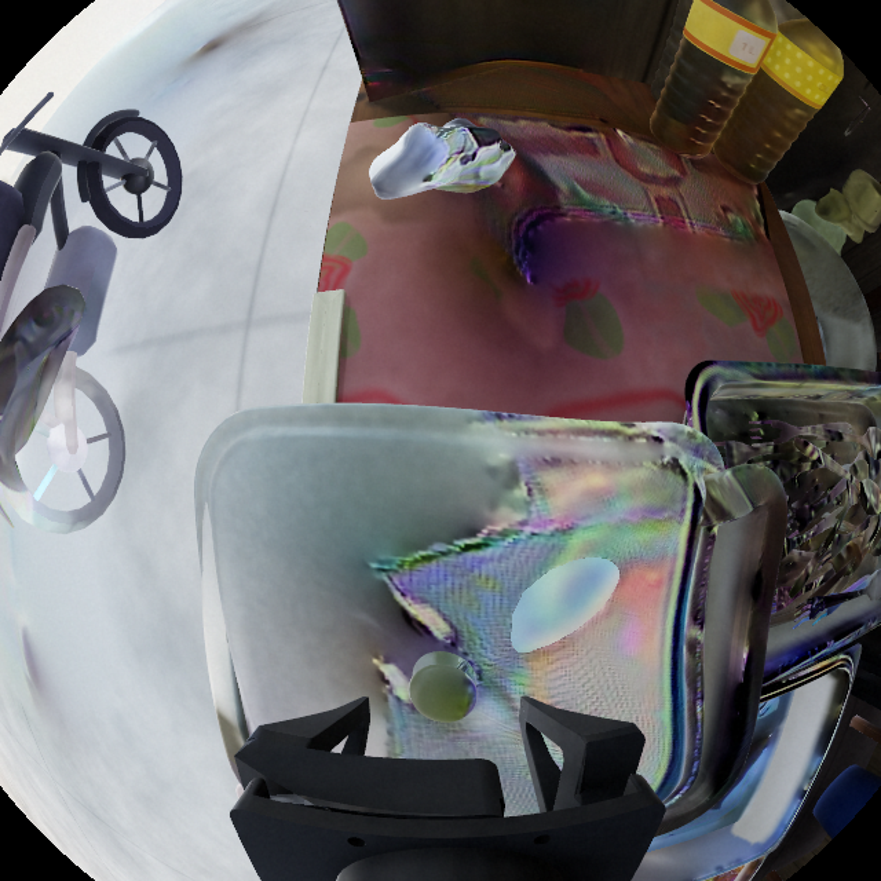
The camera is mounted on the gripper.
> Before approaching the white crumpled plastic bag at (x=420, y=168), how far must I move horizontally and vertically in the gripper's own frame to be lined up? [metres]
0.019 m to the left, 0.362 m up
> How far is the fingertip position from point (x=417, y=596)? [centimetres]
5.8 cm
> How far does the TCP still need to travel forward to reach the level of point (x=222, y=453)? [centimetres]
3.2 cm
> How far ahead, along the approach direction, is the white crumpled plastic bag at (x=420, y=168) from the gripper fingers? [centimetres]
8.6 cm
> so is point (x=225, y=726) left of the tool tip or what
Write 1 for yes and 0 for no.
1
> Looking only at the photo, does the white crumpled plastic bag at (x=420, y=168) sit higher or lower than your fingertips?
higher
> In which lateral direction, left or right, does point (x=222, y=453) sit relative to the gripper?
left
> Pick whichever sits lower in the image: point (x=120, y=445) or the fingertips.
the fingertips
